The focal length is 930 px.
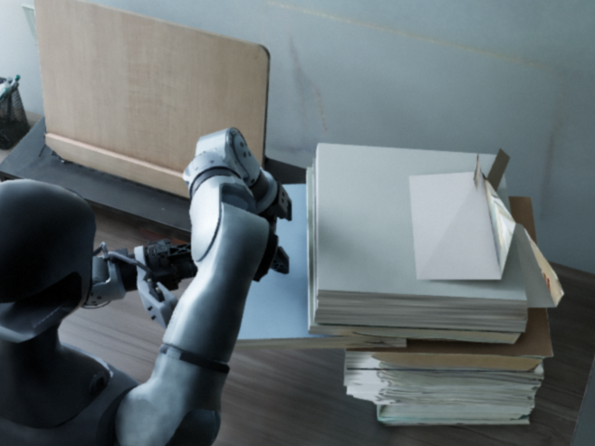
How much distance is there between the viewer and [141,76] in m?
1.349

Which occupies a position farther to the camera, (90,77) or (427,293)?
(90,77)

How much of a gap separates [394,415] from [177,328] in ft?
1.530

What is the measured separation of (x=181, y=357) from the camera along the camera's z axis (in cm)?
84.5

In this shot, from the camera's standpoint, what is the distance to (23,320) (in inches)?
34.10

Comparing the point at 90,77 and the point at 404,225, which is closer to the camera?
the point at 404,225

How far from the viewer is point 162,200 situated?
1422 millimetres

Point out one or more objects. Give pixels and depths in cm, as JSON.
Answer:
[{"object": "wooden book stand", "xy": [128, 121], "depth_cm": 140.2}, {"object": "stacked book", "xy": [358, 331], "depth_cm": 110.2}]

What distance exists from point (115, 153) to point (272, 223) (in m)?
0.432

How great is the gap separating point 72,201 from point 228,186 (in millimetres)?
164

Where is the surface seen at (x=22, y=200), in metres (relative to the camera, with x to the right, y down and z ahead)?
(-0.232, -0.019, 0.792)

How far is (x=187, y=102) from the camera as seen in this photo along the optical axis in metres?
1.339

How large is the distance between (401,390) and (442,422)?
11.3cm

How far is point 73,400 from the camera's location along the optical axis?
85.6 cm

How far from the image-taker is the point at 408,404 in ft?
3.953

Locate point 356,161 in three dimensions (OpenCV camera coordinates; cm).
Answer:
(7.7, -8.0, 121.0)

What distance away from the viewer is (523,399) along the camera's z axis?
1.150m

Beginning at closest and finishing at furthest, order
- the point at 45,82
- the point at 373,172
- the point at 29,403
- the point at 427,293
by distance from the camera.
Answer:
1. the point at 29,403
2. the point at 427,293
3. the point at 373,172
4. the point at 45,82
